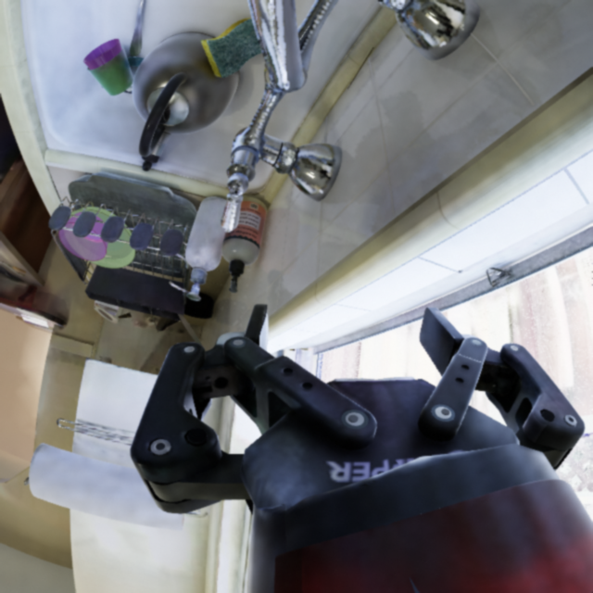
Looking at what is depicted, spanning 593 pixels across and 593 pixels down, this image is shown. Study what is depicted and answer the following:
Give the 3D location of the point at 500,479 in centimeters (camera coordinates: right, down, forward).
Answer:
(3.0, 2.7, 3.2)

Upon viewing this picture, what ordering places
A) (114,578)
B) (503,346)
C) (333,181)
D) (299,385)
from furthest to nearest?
(114,578) → (333,181) → (503,346) → (299,385)

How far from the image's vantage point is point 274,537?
0.04 m

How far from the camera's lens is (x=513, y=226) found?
137 mm

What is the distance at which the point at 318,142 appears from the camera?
0.38m

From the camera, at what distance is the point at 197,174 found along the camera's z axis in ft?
1.73

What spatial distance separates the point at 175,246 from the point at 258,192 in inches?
7.47

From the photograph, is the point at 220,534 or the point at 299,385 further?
the point at 220,534

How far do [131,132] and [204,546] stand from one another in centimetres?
89.9

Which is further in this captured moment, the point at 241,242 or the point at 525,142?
the point at 241,242

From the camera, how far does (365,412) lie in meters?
0.07

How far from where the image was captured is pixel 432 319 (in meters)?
0.15

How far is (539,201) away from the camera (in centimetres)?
11.3

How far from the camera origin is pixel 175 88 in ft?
1.05

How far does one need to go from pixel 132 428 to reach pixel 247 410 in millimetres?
575

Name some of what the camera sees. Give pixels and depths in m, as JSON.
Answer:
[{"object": "dish rack", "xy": [148, 203], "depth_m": 0.552}, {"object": "sponge", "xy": [224, 48], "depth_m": 0.337}, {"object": "faucet spout", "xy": [281, 52], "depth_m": 0.146}, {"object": "steel kettle", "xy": [166, 68], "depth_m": 0.338}, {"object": "paper towel roll", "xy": [56, 470], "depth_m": 0.332}]

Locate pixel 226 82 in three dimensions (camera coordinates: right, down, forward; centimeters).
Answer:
(-11.6, -35.5, 40.3)

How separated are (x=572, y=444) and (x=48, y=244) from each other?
1.96 m
